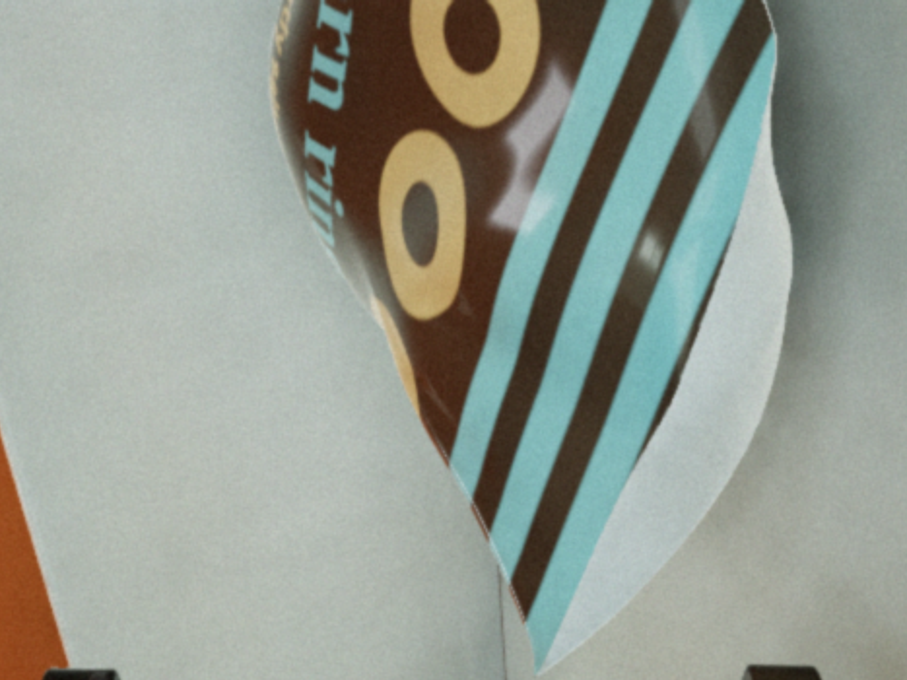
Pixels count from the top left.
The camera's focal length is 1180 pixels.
Depth-wise, along the approach, the snack bag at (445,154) lies in front of the fingers by 0.054 metres.
Aligning the TCP with the surface at (115,10) requires a shift to the left.
To bring the tool in line with the surface at (193,548), nudge it left.
The lateral shift required before the jaws line up with the snack bag is 0.002 metres right.
The fingertips would draw level with the surface at (193,548) after a forward move of 0.096 metres.
The fingertips would draw level with the surface at (115,10) after a forward move of 0.122 metres.
